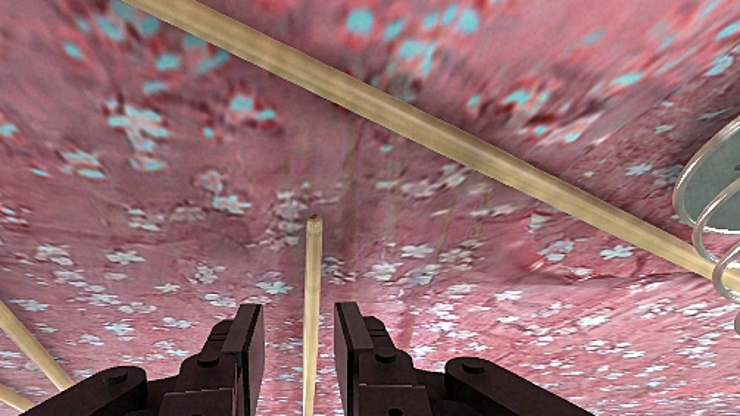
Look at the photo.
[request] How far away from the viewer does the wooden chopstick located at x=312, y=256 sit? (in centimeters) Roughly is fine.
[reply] 15 cm
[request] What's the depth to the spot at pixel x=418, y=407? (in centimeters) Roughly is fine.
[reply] 8 cm
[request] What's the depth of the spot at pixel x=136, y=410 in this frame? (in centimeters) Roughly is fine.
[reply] 9 cm
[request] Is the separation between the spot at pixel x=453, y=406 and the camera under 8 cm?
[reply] no
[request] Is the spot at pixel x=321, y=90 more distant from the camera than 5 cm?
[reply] yes
